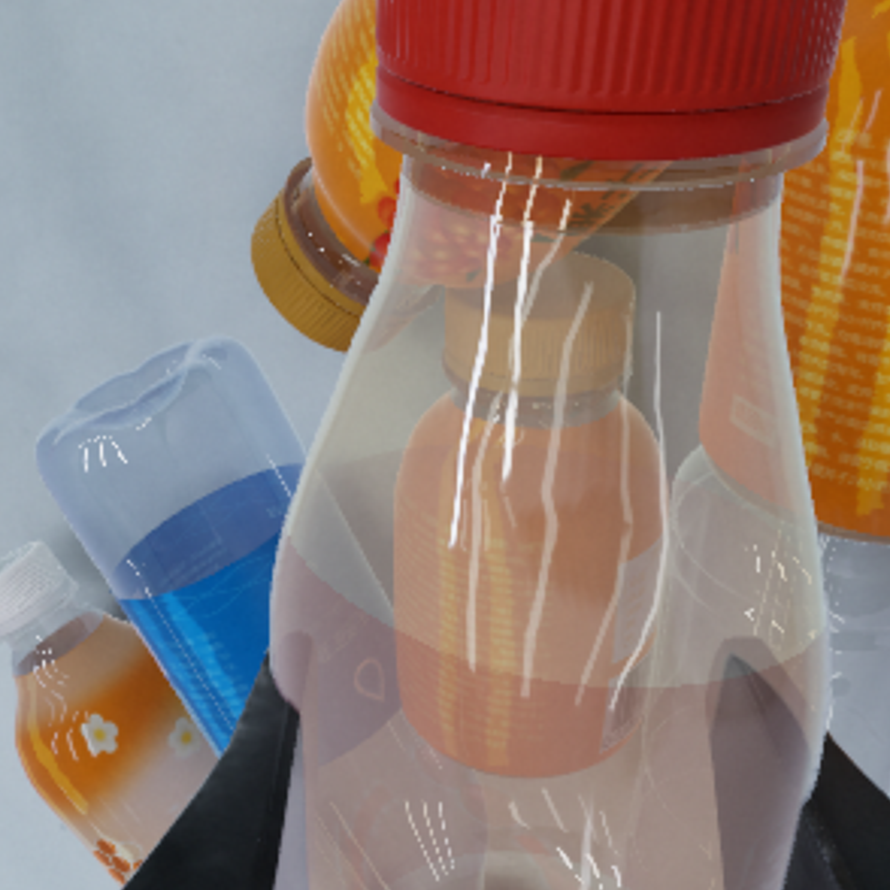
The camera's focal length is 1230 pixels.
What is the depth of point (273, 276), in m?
0.26
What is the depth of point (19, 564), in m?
0.37
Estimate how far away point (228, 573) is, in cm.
30.8
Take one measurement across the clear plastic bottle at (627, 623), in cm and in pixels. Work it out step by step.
True size ≈ 6.2 cm
Endpoints: (270, 623), (828, 623)
Apparent size = 828 - 270 = 558 px
